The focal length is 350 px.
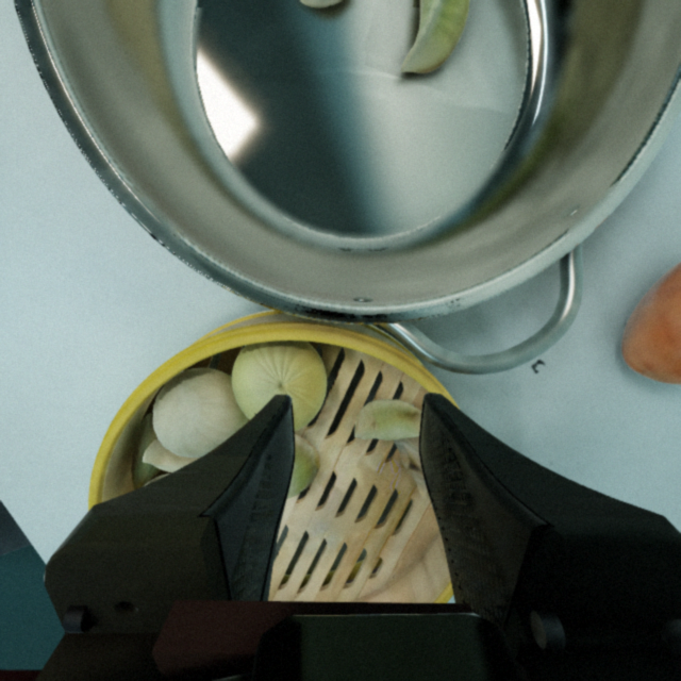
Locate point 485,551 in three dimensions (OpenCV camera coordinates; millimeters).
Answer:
(26, 38, 64)

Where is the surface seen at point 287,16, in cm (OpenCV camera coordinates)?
(-2.9, -18.1, 19.7)

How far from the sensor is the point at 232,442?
8.6 cm

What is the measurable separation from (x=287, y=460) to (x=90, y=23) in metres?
0.21

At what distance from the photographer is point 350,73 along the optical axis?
0.20 m

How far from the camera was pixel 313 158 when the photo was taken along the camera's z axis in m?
0.21

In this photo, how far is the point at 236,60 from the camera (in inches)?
7.90

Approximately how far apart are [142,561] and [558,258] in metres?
0.18

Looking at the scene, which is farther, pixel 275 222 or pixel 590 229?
pixel 275 222

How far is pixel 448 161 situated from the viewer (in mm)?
218

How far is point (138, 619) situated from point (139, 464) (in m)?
0.18

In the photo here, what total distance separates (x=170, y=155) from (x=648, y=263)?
12.10 inches

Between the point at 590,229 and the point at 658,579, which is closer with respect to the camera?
the point at 658,579

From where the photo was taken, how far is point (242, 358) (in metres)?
0.18

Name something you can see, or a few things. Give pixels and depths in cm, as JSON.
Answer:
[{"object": "pale green food", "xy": [441, 33], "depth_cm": 18.7}, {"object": "pale green dumpling", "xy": [396, 419], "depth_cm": 21.1}]

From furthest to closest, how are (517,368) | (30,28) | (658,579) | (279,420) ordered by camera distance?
(517,368) → (30,28) → (279,420) → (658,579)

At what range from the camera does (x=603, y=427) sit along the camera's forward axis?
0.872 feet

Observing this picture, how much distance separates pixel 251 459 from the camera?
7.7 cm
